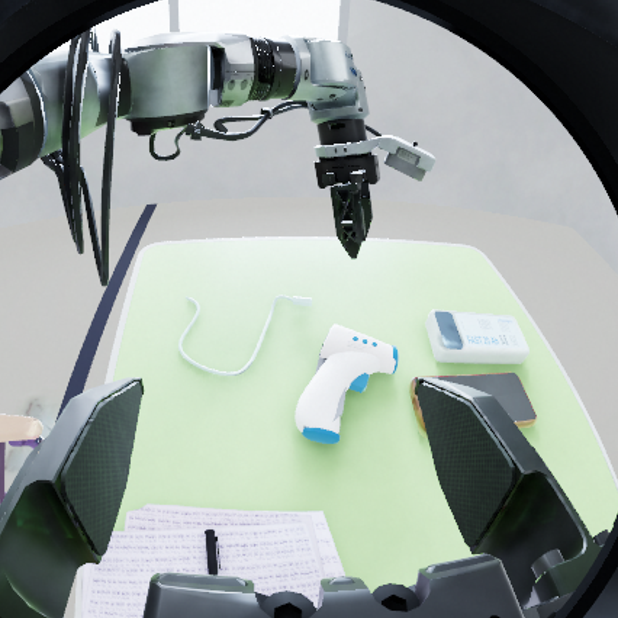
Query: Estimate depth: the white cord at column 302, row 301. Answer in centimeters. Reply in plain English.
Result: Estimated at 47.8 cm.
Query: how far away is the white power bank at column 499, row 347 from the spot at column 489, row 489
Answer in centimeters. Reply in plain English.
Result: Roughly 43.2 cm.
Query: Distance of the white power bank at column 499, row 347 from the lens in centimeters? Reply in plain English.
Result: About 44.4 cm.
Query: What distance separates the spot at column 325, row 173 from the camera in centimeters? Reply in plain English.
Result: Estimated at 36.5 cm.
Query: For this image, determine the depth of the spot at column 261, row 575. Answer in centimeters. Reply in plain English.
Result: Somewhere near 24.4 cm.
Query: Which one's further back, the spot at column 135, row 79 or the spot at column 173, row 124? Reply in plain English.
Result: The spot at column 173, row 124 sits farther back.
